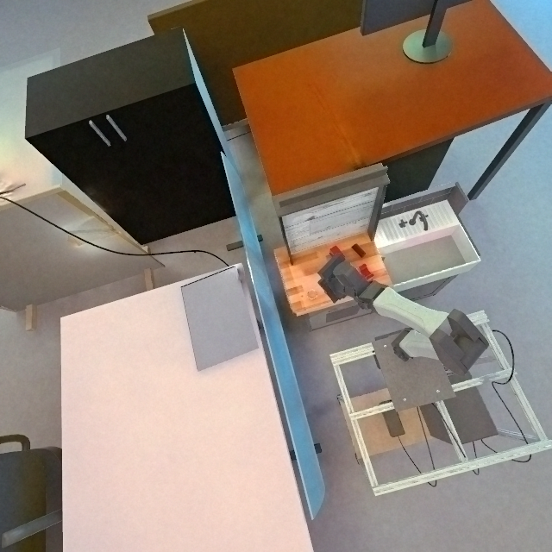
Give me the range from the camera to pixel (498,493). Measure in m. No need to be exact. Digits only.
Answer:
1.4
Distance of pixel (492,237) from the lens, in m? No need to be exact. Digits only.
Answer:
1.8
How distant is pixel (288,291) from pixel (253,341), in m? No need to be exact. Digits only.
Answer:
0.3
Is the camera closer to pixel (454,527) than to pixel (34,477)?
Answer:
Nope
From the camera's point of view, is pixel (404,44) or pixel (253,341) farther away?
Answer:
pixel (404,44)
